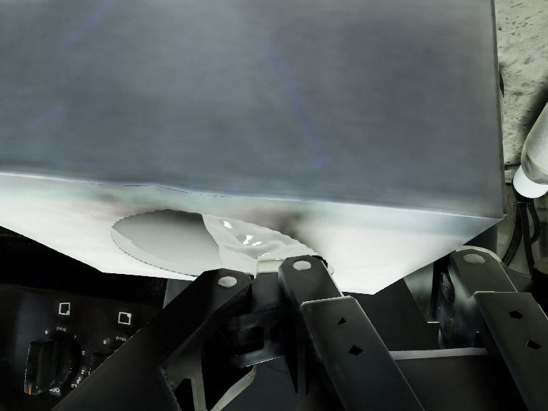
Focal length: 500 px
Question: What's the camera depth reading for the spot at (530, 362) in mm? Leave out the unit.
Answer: 84

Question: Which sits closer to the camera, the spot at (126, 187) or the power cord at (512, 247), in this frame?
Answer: spot at (126, 187)

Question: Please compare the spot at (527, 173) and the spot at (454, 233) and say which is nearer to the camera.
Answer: spot at (454, 233)

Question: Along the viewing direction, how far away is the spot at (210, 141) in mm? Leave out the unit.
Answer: 94

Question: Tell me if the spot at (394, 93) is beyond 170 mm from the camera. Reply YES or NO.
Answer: NO

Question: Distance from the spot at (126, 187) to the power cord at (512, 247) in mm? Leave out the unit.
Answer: 557

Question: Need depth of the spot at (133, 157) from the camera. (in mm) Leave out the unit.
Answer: 93

